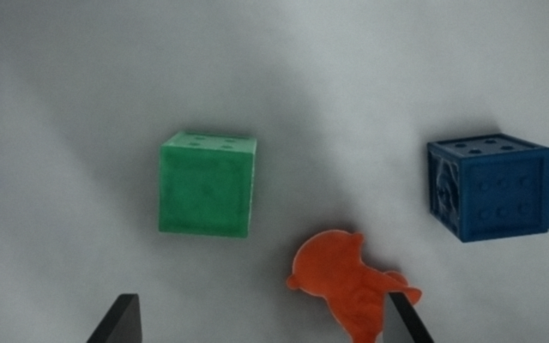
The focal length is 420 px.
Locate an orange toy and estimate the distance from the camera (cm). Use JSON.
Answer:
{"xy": [344, 293], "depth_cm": 28.7}

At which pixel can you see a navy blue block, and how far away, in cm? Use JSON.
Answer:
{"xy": [485, 206], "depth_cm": 25.5}

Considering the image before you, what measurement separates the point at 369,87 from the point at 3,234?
28.6 centimetres

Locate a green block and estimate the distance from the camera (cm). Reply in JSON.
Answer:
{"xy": [204, 166], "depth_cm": 24.5}

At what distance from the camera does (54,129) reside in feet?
0.957

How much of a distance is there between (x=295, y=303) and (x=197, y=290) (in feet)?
0.253

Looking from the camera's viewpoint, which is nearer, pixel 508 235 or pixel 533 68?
pixel 508 235

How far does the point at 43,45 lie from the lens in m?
0.277

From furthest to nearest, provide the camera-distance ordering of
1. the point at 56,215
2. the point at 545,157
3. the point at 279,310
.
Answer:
the point at 279,310 > the point at 56,215 > the point at 545,157

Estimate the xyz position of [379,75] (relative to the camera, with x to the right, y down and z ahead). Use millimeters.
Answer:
(71, -66, 286)

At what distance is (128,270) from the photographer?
1.049ft

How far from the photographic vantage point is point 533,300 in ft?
1.089

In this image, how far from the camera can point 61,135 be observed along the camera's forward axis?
0.961 ft

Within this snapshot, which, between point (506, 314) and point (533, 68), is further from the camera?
point (506, 314)

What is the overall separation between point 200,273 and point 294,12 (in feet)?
0.657

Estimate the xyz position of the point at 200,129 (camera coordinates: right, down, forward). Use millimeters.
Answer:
(-52, -29, 293)

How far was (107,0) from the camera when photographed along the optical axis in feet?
0.889

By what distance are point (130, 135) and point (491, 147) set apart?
241mm

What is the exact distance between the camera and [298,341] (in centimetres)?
33.8

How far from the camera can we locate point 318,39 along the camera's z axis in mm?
279
